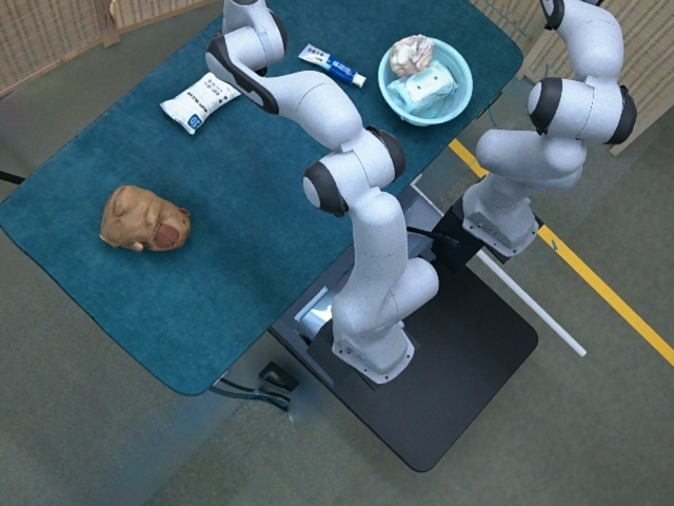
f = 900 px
depth of the brown plush toy at (135, 220) (metres) = 2.19
the white wipes pack at (201, 97) depth value (metres) = 2.40
the surface at (27, 219) distance from lens (metres) = 2.27
farther object (the surface at (16, 213) | the surface at (650, 8)) = surface at (650, 8)
farther of the surface at (262, 304) and the surface at (469, 421) = surface at (469, 421)
farther one between the surface at (374, 51) and the surface at (610, 115) = surface at (374, 51)
